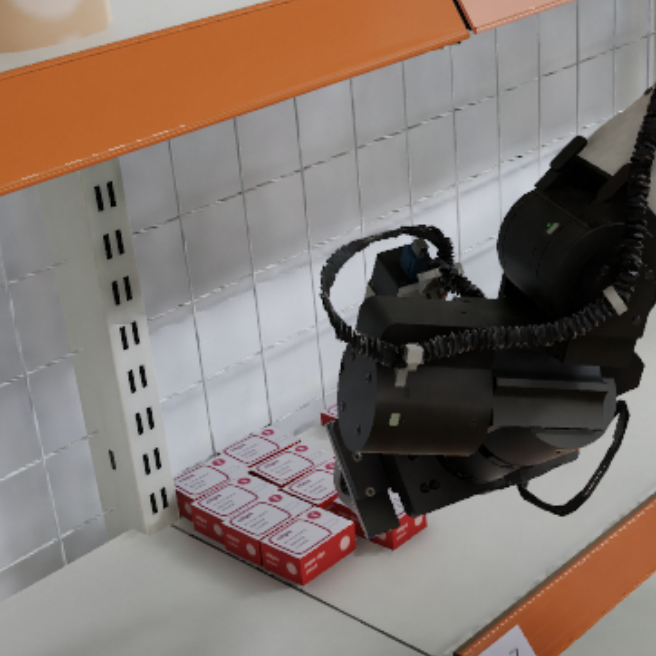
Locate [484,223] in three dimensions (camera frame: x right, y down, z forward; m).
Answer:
(0.153, -0.102, 1.283)

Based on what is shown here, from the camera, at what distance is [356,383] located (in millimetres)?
618

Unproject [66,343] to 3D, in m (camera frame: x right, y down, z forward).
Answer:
(-0.190, 0.011, 0.955)

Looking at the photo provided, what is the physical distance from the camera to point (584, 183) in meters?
0.633

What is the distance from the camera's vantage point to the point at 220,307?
1.056 m

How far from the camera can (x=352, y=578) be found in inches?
34.43

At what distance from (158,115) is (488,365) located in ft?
0.668

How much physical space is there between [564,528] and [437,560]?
95 mm

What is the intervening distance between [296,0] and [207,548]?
18.87 inches

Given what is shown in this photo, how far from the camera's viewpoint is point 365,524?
714 mm

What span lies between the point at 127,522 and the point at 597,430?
1.466 feet

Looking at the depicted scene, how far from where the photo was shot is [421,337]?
595mm

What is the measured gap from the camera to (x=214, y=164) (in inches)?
40.10

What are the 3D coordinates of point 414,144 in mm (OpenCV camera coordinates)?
(77, -165, 1181)

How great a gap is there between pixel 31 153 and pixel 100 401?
481 mm

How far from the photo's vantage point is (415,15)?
59.3cm

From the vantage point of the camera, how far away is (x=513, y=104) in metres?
1.273
